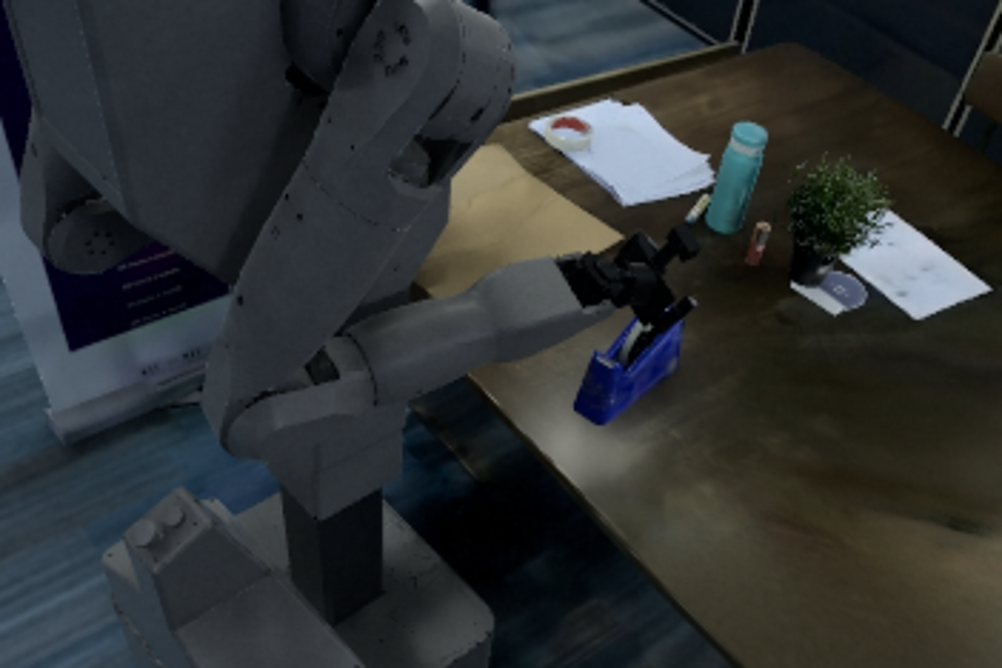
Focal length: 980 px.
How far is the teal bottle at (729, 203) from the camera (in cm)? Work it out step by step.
Actual span ≈ 16.7 cm
Edges: (721, 233), (745, 149)
Apparent span = √((745 - 721)² + (233 - 149)²) = 87 px
Distance from the camera = focal length · actual span / apparent span = 980 · 16.7 / 87 = 188.1 cm
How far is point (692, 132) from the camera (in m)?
2.078
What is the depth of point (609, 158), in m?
1.944
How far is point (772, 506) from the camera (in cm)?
142.4
